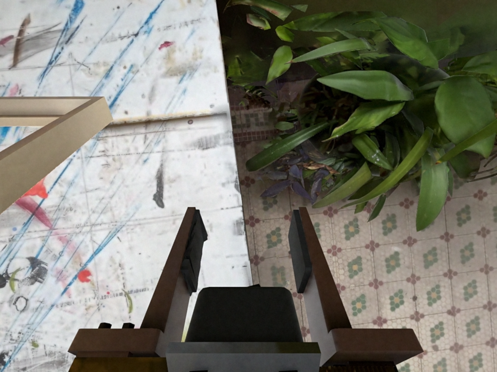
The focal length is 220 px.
Ignoring sideways offset, the green leafy potted plant at (383, 107) is ahead of the fingertips along the tool axis by 0.306 m.
Counting only the direction the gripper points, the spot at (20, 108) is ahead of the jaw tips by 0.075 m.
Laterally, the green leafy potted plant at (383, 107) lies away from the gripper tips by 0.244 m to the right.
